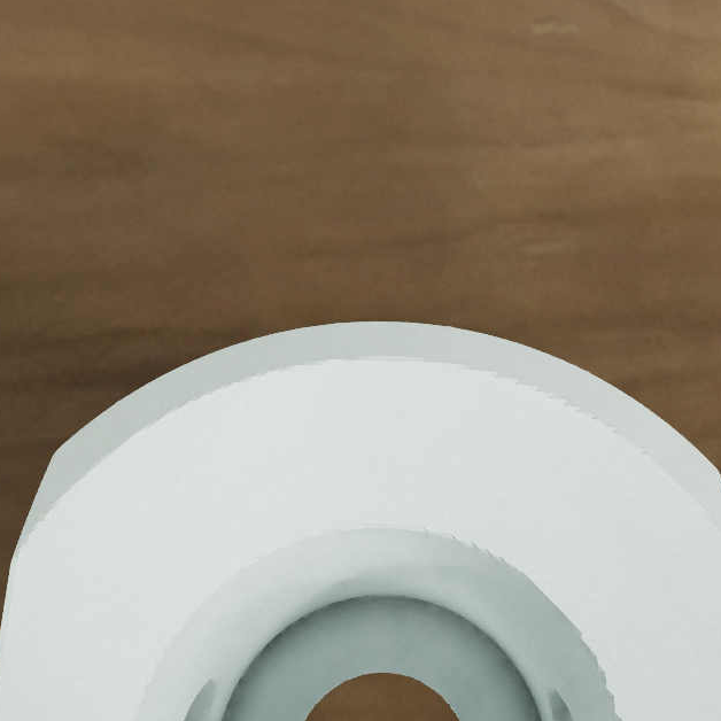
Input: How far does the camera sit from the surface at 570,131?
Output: 0.292 m.
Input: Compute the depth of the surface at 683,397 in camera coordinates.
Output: 0.267 m.
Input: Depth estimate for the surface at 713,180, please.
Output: 0.295 m.
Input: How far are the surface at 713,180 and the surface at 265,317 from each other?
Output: 0.135 m.
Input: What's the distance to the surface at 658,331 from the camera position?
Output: 0.273 m.
